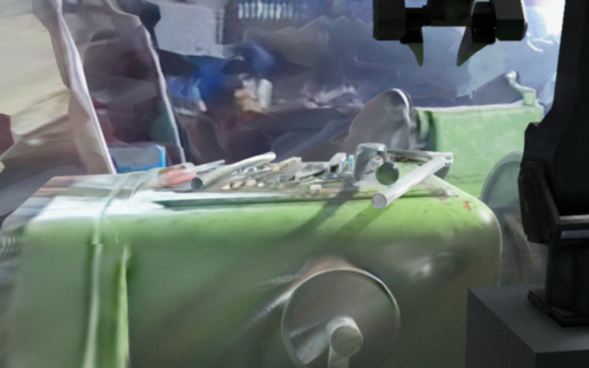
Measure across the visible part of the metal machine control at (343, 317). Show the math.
Real span ≈ 15.9 cm
Endpoints: (281, 317), (400, 317)
Span in pixels = 400 - 281 = 119 px
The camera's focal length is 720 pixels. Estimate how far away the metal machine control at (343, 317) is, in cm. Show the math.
Depth = focal length × real span / span in pixels = 720 × 15.9 / 119 = 96.2 cm
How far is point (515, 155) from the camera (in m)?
1.134
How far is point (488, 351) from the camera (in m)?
0.612
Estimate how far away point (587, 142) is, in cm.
55.9
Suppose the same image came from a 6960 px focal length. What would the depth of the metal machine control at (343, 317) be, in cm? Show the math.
Depth = focal length × real span / span in pixels = 6960 × 15.9 / 119 = 929.9 cm
